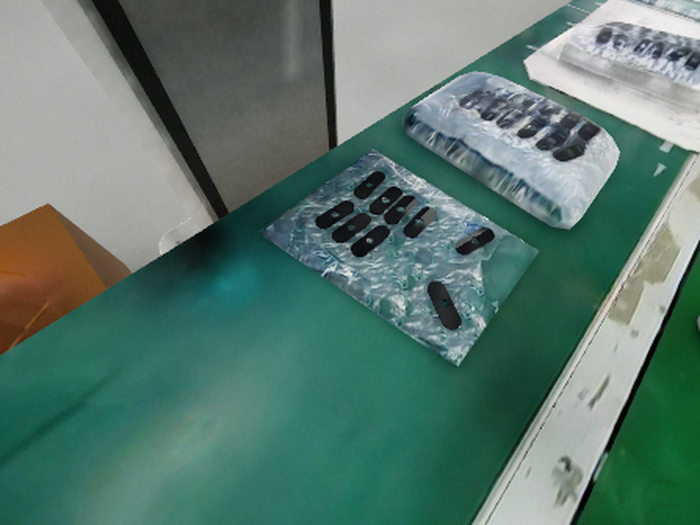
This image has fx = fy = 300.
Q: Which sits closer to the camera, the black oval cover plate at pixel [450, 317] or the spot at [220, 110], in this frame?
A: black oval cover plate at pixel [450, 317]
Q: What's the distance from my viewpoint to the clear plastic sheet at pixel [386, 275], in millimeters? Just the number.
A: 251
Q: Depth estimate for the spot at [617, 108], please. I need it in millimeters. Just the number.
A: 383
Q: Tell which is farther away: the spot at [620, 433] or the spot at [213, 63].
A: spot at [213, 63]
